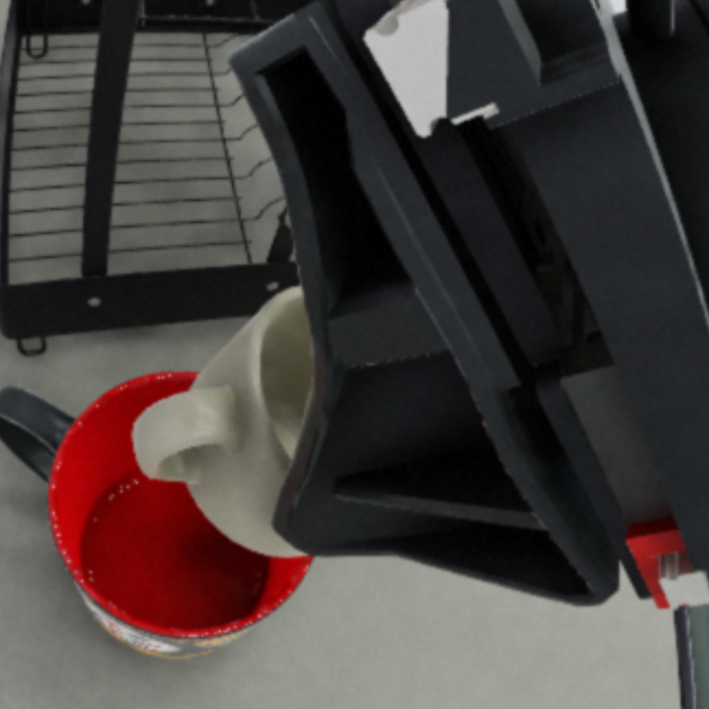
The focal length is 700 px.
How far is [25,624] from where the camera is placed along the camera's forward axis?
303 mm

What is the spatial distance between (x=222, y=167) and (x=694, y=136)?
449 millimetres

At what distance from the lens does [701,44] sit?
64 millimetres

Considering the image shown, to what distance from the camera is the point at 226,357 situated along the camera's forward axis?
0.559 feet

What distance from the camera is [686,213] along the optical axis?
0.214ft

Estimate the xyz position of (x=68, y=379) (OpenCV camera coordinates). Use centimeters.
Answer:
(-16.2, 1.4, 37.2)

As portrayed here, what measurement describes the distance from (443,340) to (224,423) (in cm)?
8.3

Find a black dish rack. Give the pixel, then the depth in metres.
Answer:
[239,1], 0.495 metres

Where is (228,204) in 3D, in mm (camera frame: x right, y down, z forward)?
(-87, -102, 464)

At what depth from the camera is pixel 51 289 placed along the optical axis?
0.319 m

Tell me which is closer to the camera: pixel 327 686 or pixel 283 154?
pixel 283 154

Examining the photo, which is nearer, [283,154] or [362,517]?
[283,154]

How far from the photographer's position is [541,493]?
9.3 cm

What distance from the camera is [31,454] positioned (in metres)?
0.307

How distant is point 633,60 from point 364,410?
7.3 centimetres

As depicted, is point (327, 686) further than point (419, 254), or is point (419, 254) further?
point (327, 686)

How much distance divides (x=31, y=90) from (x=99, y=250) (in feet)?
0.806

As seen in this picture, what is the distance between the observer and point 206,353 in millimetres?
406
